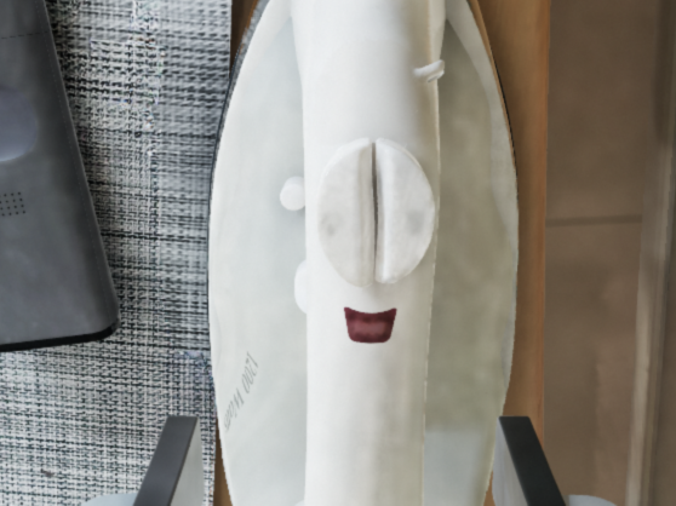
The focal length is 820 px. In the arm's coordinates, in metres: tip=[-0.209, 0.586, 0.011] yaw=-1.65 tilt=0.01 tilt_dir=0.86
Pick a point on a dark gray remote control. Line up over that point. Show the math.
Dark gray remote control: pixel (3, 133)
Where the gripper would land: (346, 424)
Offset right in the image ≈ -0.117 m
Offset up in the image ≈ 0.053 m
Image right, in the arm's axes = (cos(yaw), sin(yaw)) = (cos(-1.65), sin(-1.65)) = (-0.079, -0.997)
Image up, in the arm's axes = (-sin(yaw), cos(yaw)) = (0.997, -0.079)
Move = offset right × image right + offset up × image up = -0.117 × (-0.079, -0.997) + 0.053 × (0.997, -0.079) = (0.062, 0.112) m
New position = tip + move = (-0.209, 0.586) + (0.062, 0.112) = (-0.147, 0.698) m
Distance to move = √(0.062² + 0.112²) = 0.128 m
Lined up already (within 0.02 m)? 0.128 ≥ 0.02, so no
